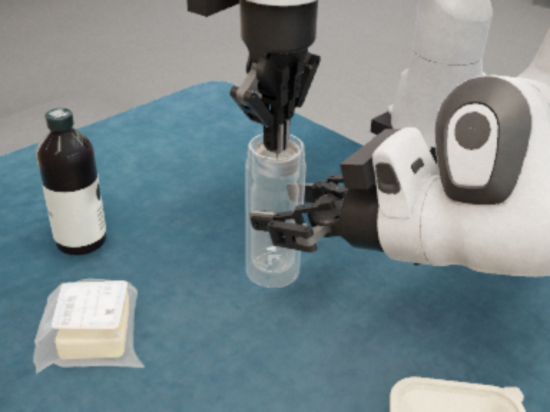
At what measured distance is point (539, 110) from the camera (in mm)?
541

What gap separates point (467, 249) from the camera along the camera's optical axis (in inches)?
22.57

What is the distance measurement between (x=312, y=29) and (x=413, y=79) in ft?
1.463

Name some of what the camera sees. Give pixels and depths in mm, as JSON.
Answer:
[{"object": "dark bottle", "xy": [65, 176], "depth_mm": 765}]

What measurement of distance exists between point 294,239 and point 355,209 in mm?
72

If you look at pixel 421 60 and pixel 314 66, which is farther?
pixel 421 60

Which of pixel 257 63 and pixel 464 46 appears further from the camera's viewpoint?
pixel 464 46

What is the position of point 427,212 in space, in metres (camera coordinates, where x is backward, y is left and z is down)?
(-0.594, -0.140, 0.006)

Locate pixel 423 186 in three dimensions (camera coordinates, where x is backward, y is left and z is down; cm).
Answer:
(-61.0, -13.9, -1.8)

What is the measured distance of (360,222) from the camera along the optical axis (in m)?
0.646

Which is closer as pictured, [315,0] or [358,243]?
[315,0]

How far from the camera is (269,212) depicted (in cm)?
72.0

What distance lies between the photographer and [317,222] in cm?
67.6

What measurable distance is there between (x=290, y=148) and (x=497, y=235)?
0.272 metres

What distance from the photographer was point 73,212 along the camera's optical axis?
0.795 meters

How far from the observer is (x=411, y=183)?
60.6 centimetres

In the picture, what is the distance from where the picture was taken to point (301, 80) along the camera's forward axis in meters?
0.701

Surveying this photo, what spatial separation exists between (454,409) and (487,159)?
0.256 metres
